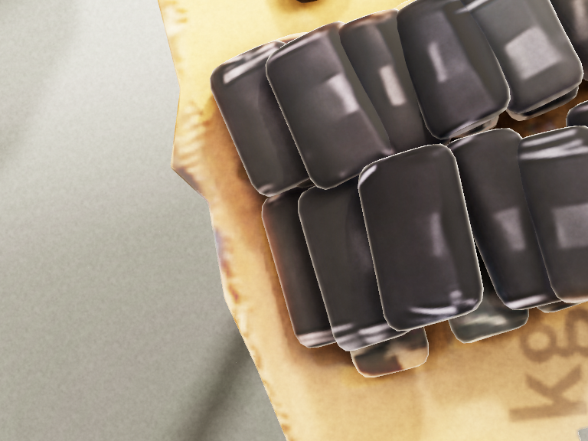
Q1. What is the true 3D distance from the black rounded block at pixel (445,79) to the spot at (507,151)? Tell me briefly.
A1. Around 4.4 cm.

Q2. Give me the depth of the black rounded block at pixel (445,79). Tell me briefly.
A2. Depth: 59.6 cm.

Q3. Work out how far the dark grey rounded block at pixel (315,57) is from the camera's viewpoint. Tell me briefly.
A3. Estimated at 61.2 cm.

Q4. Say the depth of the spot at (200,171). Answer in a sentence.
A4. The depth is 65.2 cm.

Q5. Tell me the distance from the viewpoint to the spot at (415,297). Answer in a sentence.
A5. Its depth is about 57.6 cm.

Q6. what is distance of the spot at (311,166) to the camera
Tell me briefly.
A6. 60.7 cm from the camera.

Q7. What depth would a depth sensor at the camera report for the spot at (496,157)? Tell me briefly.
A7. 58.9 cm or so.

